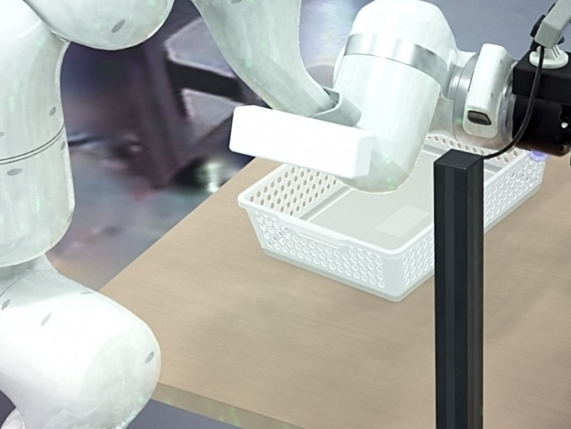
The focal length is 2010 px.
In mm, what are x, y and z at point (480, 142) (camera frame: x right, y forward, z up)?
(184, 1896, 68)

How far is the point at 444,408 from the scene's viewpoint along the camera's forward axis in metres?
1.32

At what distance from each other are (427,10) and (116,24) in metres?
0.41

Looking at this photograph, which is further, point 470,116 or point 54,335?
point 470,116

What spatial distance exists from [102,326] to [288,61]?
28.2 cm

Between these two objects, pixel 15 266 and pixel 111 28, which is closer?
pixel 111 28

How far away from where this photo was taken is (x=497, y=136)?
1.88 m

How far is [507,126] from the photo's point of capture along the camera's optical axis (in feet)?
6.17

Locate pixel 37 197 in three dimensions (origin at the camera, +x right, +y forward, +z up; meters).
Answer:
(-0.197, 1.592, 0.014)

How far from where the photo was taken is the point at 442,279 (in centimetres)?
128.0

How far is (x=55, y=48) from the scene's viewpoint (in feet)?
5.10

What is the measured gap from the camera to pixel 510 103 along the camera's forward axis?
6.145 feet

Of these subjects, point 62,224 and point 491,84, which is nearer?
point 62,224

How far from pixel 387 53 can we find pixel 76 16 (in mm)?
396

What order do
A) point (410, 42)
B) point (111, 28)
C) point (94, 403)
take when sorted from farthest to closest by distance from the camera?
point (410, 42) → point (94, 403) → point (111, 28)

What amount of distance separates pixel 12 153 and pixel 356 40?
40.4 centimetres

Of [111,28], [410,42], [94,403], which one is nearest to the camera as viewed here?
[111,28]

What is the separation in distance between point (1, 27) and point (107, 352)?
275 millimetres

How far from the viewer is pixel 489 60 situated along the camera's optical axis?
6.005ft

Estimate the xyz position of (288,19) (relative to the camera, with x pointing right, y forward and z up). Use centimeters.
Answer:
(0.3, 169.1, 16.4)

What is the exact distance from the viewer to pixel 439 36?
183.0 cm

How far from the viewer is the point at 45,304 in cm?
164.6

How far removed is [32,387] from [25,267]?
112mm
